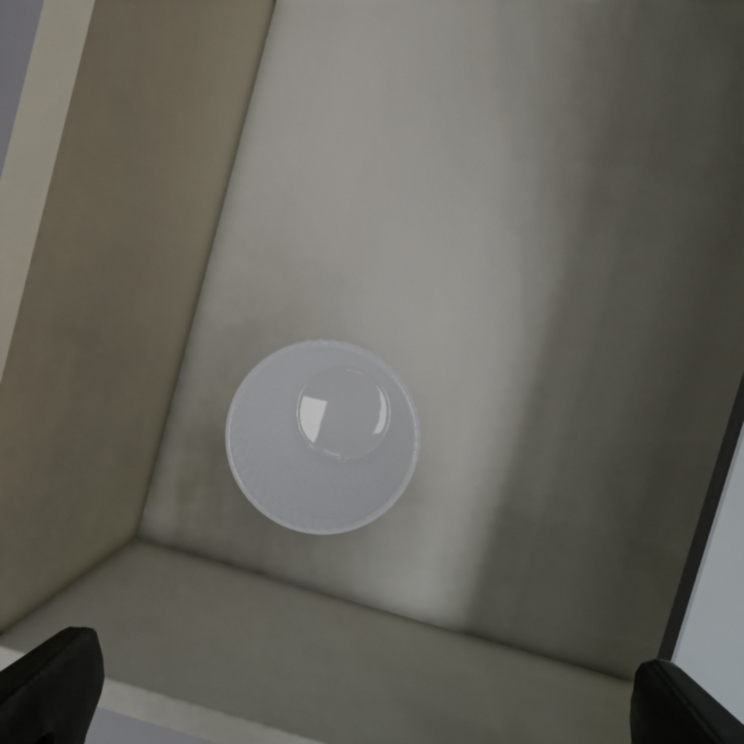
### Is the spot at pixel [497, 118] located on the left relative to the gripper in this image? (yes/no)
no

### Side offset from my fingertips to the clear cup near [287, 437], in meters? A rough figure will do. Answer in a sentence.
The lateral offset of the clear cup near [287, 437] from the gripper fingertips is 0.05 m left.

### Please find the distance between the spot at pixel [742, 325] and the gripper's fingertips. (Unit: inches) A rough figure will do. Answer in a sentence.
The separation between the fingertips and the spot at pixel [742, 325] measures 12 in.

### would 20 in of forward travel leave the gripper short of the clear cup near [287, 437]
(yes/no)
no

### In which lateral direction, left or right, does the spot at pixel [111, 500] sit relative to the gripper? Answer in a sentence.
Horizontally, the spot at pixel [111, 500] is offset from the gripper to the left.

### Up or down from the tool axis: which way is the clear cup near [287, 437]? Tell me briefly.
Shift down.

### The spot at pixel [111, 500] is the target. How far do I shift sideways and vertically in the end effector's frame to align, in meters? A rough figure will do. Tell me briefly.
Move the gripper 0.14 m left and 0.09 m down.

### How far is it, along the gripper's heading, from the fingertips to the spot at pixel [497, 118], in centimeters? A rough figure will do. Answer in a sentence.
Along the tool axis, the spot at pixel [497, 118] sits beyond the tool tip by 27 cm.

